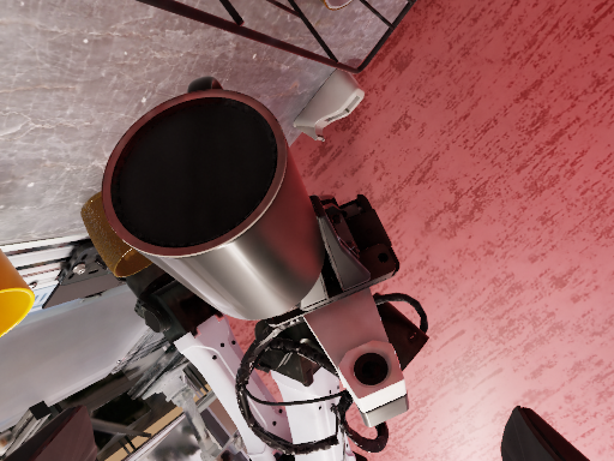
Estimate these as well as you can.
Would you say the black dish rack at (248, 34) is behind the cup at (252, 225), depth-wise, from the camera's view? Yes
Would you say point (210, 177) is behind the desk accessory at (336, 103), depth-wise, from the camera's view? No
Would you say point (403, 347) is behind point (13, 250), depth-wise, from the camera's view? No
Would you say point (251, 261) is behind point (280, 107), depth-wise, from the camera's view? No
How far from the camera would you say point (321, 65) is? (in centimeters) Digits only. 62.8
